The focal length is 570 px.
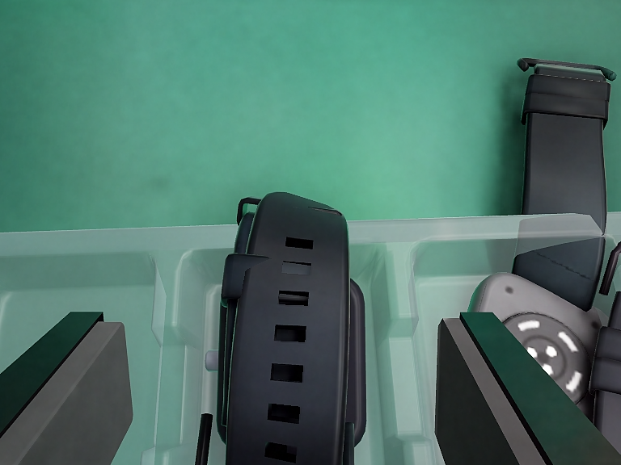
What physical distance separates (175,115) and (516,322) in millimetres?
120

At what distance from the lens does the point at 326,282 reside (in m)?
0.103

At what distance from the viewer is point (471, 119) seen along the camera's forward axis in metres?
0.184

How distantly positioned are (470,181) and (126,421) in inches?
5.21

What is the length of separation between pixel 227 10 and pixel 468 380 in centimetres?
17.8

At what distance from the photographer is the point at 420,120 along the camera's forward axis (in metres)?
0.184

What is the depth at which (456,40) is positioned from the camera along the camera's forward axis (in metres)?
0.197

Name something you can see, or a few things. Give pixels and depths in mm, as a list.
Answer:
- buckled watch [306,397]: 94 mm

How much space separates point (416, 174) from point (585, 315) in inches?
2.44

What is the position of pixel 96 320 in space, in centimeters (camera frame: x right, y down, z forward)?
(-2.6, 1.1, 7.0)

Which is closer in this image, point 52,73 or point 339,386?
point 339,386

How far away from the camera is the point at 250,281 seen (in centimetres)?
10.3

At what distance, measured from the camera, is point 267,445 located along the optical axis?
0.097 m

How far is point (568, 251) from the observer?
14.6 centimetres

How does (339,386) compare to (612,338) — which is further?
(612,338)

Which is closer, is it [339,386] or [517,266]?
[339,386]

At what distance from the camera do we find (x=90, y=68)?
7.59 inches

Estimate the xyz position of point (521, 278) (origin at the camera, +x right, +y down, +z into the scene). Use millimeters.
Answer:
(56, 12, 153)
